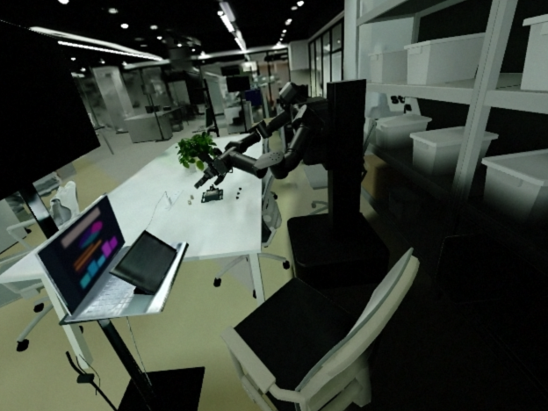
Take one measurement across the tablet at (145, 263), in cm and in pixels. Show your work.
Real size ≈ 14.4 cm
Edge pixels: (128, 249), (163, 278)
Size in the image = √((163 − 128)² + (278 − 249)²) = 45 px
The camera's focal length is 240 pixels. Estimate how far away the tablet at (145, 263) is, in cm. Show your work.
Depth = focal length × real size / size in the image = 240 × 14.4 / 45 = 76.8 cm
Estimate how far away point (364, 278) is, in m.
1.556
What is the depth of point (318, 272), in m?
1.515
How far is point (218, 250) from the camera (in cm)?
105.5
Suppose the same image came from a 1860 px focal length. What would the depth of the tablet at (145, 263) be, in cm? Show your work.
Depth = focal length × real size / size in the image = 1860 × 14.4 / 45 = 595.2 cm
